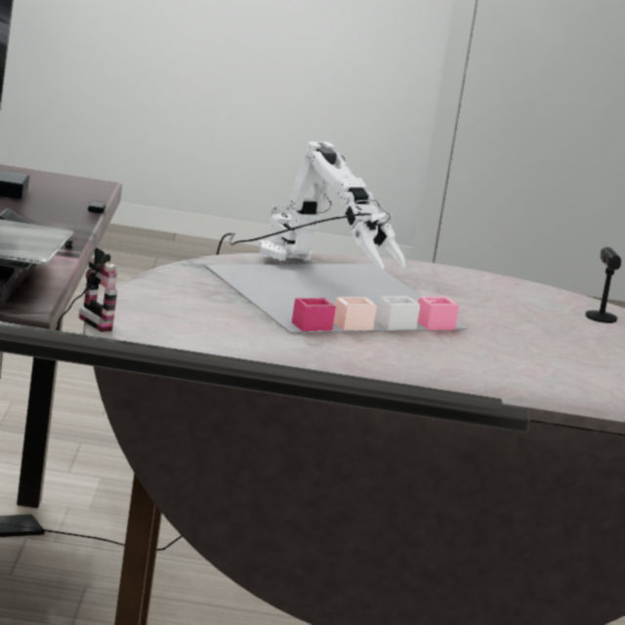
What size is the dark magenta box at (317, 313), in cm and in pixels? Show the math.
True size ≈ 7.8 cm
Opposite edges: (292, 313), (334, 313)
Size in the image = 334 − 292 = 42 px
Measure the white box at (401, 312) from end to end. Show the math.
True size ≈ 8.0 cm
Opposite edges: (376, 312), (418, 312)
Size in the image = 418 − 376 = 42 px
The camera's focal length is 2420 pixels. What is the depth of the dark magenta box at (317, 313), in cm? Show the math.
Distance = focal length × true size ÷ size in the image = 2420 × 7.8 ÷ 42 = 449.4 cm
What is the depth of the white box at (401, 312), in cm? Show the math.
Distance = focal length × true size ÷ size in the image = 2420 × 8.0 ÷ 42 = 461.0 cm
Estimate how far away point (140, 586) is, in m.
4.426
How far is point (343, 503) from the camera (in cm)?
431.5
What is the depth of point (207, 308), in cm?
451.5
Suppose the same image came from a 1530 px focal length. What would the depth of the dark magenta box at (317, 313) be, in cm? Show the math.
Distance = focal length × true size ÷ size in the image = 1530 × 7.8 ÷ 42 = 284.1 cm
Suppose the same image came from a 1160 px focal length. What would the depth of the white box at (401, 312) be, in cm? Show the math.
Distance = focal length × true size ÷ size in the image = 1160 × 8.0 ÷ 42 = 221.0 cm
